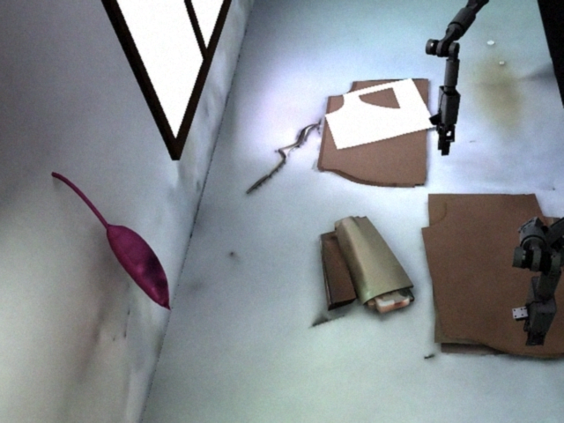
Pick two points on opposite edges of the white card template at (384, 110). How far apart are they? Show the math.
True size ~ 37.2 cm
Opposite edges: (328, 125), (423, 101)
Apparent size = sqrt((423 - 328)**2 + (125 - 101)**2) = 98 px
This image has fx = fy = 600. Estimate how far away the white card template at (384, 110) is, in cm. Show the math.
Depth = focal length * true size / apparent size = 600 * 37.2 / 98 = 227.8 cm
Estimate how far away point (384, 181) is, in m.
2.068
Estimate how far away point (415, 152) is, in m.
2.129
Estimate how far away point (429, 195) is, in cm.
197.4
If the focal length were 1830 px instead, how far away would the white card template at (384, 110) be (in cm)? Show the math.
Depth = focal length * true size / apparent size = 1830 * 37.2 / 98 = 694.7 cm
